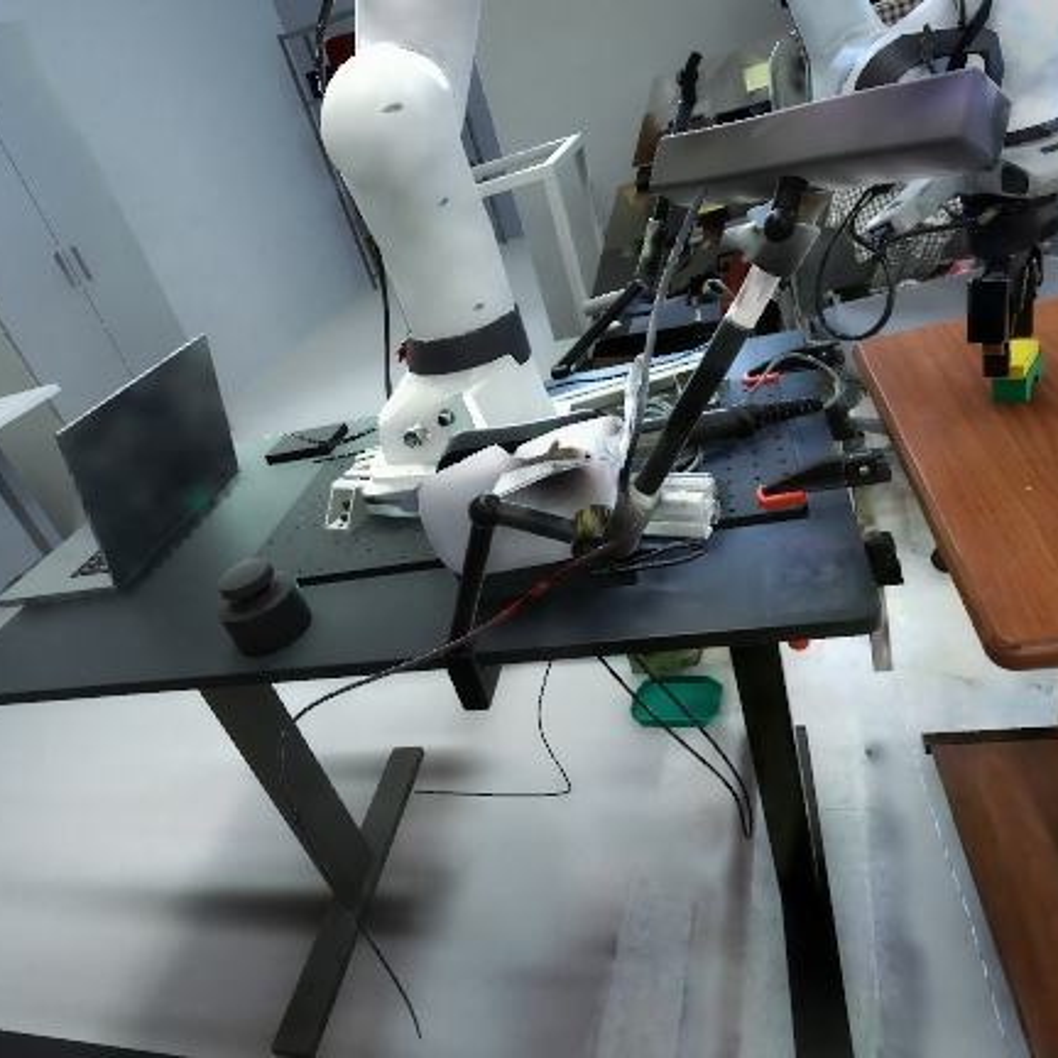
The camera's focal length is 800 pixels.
For the black stop button located at [258, 601], the width is 79 mm.
The camera is separated from the black stop button located at [258, 601] by 762 mm.
In camera coordinates, the laptop has a depth of 1035 mm.
